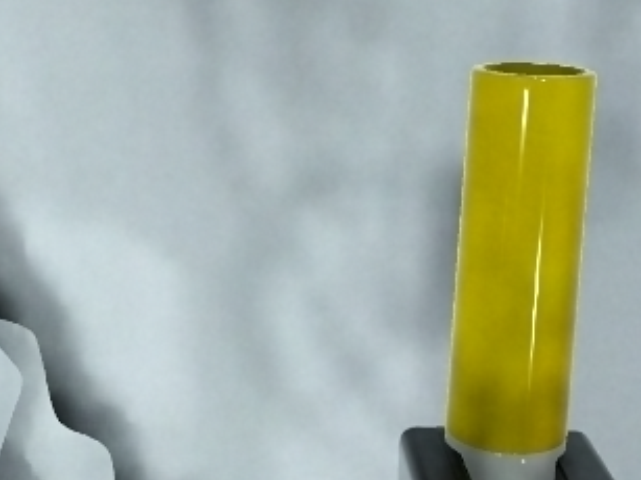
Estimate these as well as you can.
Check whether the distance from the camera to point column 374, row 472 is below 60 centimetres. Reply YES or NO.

YES

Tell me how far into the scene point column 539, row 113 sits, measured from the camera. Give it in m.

roughly 0.144 metres

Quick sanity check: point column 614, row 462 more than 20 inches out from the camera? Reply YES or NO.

NO

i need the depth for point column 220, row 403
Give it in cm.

roughly 24.6 centimetres

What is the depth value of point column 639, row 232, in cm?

roughly 24.0 centimetres

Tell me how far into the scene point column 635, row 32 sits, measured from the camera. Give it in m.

roughly 0.231 metres

